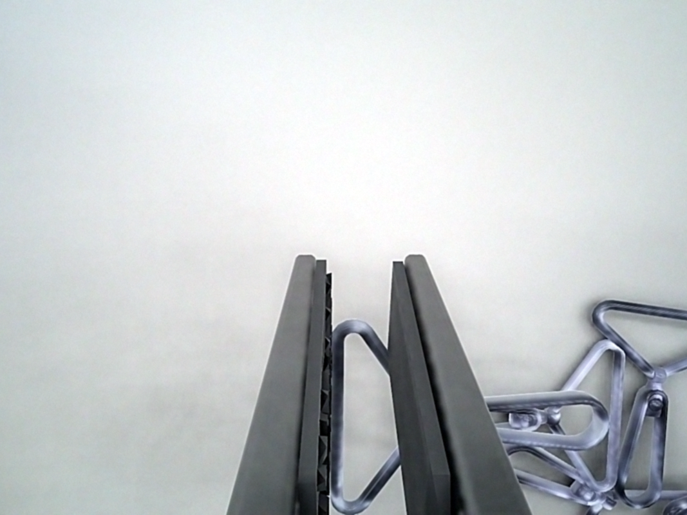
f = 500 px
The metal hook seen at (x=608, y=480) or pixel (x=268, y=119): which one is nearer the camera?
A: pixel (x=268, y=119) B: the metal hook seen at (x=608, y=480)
A
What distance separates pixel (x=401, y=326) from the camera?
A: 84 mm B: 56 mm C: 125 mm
A
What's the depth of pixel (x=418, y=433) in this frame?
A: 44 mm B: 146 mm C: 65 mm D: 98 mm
C
